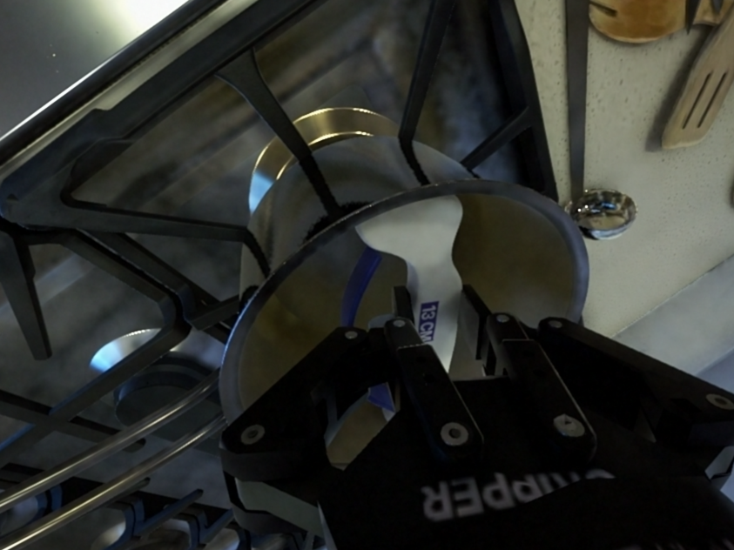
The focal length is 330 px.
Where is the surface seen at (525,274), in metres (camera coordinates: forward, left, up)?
(0.188, -0.096, 0.001)

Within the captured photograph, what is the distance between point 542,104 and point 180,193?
0.29 m

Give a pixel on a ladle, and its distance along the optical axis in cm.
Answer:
[603, 209], 31.1 cm

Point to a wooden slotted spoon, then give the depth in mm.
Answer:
(645, 8), 222 mm

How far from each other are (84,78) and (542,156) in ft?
0.85

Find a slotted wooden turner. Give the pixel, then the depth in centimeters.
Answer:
[700,86], 25.8 centimeters

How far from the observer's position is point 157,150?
0.21m

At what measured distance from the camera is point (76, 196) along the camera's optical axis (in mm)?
210

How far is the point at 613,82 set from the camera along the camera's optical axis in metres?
0.26

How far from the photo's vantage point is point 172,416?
13.7 centimetres

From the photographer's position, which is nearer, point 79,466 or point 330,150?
point 79,466

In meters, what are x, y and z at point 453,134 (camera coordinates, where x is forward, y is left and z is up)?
(0.250, -0.070, 0.112)

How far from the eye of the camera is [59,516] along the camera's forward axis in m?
0.13

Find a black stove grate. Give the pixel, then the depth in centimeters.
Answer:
(122,125), 16.0 centimeters

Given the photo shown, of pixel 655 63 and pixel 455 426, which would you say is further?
pixel 655 63

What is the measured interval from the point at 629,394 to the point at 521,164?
0.658 ft

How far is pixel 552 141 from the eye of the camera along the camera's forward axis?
0.27m

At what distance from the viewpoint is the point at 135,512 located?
1.149ft

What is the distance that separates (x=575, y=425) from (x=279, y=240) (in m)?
0.11

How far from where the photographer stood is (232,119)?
0.739 ft

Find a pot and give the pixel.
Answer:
(510, 254)

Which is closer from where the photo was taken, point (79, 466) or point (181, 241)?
point (79, 466)
